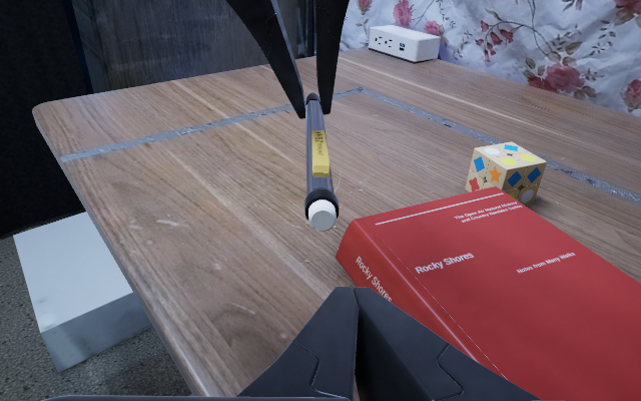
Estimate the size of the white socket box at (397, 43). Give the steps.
Actual span ~ 15.4 cm
Opposite edges: (369, 36), (438, 53)
Span in pixels = sqrt((438 - 369)**2 + (53 - 36)**2) = 71 px
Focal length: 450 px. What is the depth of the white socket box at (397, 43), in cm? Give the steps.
Distance = focal length * actual span / span in pixels = 450 * 15.4 / 71 = 97.6 cm
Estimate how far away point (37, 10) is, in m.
1.528
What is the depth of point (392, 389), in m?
0.073
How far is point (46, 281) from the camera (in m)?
1.329
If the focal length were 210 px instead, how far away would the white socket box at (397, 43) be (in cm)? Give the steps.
Distance = focal length * actual span / span in pixels = 210 * 15.4 / 71 = 45.5 cm
